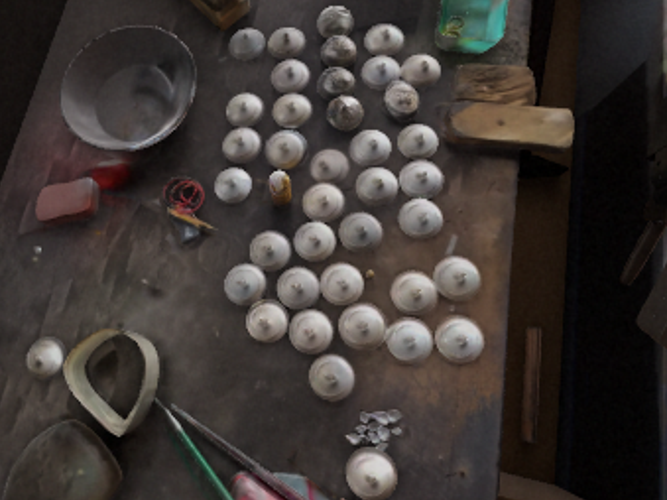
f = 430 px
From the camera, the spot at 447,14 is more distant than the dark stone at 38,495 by 137 millimetres.
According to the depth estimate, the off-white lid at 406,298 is 300 millimetres from the camera.
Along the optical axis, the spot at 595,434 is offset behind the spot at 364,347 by 89 millimetres.
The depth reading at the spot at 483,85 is 347 millimetres.
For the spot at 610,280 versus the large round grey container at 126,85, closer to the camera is the large round grey container at 126,85.
